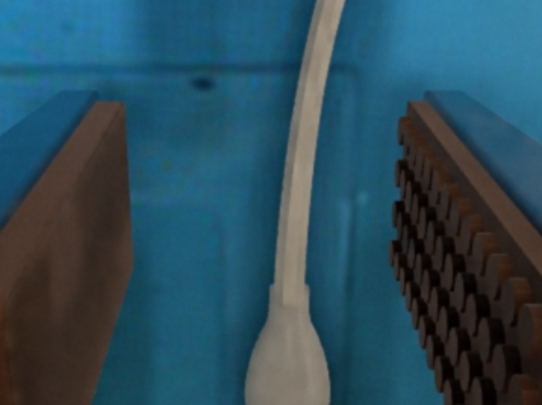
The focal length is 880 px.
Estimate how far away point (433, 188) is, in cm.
7.8
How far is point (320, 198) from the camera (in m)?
0.134
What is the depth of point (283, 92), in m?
0.128
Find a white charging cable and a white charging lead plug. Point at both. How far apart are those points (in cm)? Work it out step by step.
White charging cable: pixel (305, 153), depth ~ 12.5 cm
White charging lead plug: pixel (282, 390), depth ~ 13.7 cm
Gap across the image ~ 3.5 cm
Depth gap = 13.7 - 12.5 = 1.2 cm
Distance = sqrt(gap across the image**2 + depth gap**2) = sqrt(3.5**2 + 1.2**2) = 3.7 cm
